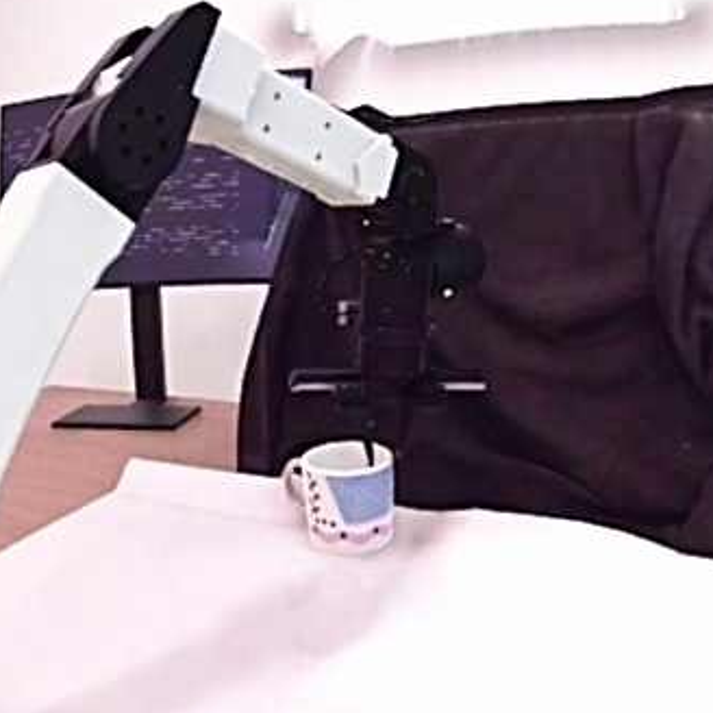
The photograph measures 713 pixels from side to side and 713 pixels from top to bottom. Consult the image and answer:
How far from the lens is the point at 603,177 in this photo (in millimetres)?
696

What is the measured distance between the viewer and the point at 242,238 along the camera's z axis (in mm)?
1128

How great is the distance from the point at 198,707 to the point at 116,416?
2.457 ft

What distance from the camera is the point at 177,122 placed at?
1.300ft

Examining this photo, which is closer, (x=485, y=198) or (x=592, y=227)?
(x=592, y=227)

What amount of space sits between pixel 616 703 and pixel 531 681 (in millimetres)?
60

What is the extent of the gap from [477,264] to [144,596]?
398mm

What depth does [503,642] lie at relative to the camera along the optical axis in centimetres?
49.9

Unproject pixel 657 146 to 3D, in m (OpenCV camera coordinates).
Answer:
(0.284, -0.216, 0.671)

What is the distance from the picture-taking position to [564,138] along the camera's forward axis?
2.344ft

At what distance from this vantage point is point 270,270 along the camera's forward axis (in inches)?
44.47

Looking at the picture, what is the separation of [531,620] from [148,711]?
29.1 centimetres

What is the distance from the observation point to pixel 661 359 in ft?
2.135

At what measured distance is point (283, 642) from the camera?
510 mm

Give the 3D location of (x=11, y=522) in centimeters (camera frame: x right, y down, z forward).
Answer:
(-38.4, 16.4, 74.6)

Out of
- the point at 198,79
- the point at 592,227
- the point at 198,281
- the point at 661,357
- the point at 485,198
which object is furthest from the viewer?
the point at 198,281

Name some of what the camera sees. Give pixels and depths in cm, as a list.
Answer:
- coffee cup (346, 479): 63.4 cm

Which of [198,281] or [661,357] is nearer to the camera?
[661,357]
